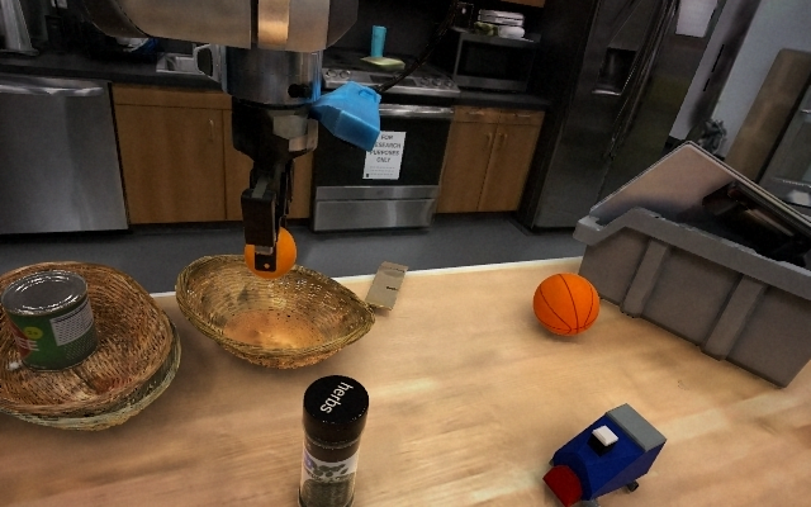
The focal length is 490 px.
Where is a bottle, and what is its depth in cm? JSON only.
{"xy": [326, 459], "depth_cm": 37.0}
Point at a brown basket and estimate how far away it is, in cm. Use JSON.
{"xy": [257, 333], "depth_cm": 59.8}
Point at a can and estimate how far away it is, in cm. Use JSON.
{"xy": [46, 326], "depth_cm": 44.6}
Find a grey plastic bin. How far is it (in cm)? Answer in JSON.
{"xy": [744, 287], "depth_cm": 63.3}
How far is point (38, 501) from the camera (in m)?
0.394
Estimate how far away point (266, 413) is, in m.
0.501
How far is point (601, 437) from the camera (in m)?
0.442
